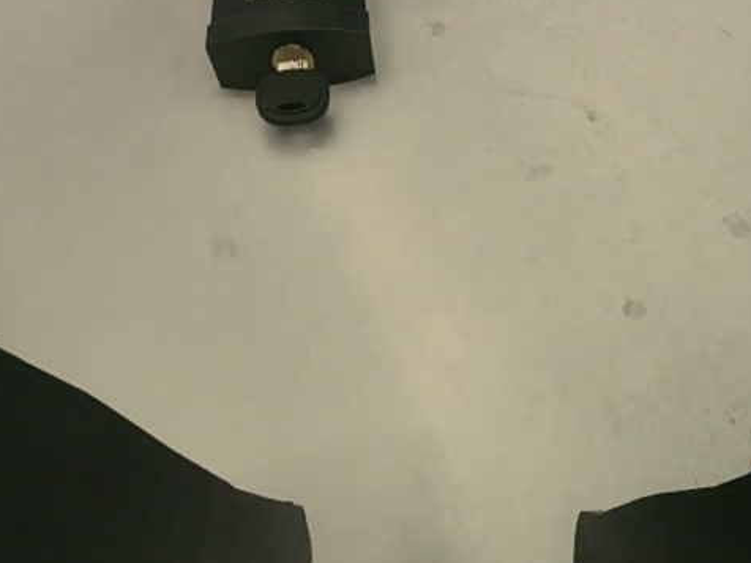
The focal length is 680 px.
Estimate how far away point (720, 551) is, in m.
0.055
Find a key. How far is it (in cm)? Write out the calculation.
Pixel: (297, 85)
Edges: (255, 93), (329, 93)
Size in pixels = 329 - 255 = 74 px
True size ≈ 2.5 cm
Depth = focal length * true size / size in pixels = 680 * 2.5 / 74 = 23.0 cm
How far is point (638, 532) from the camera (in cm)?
7.4
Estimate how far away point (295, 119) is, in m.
0.220
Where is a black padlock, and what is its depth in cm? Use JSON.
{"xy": [305, 18], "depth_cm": 22.7}
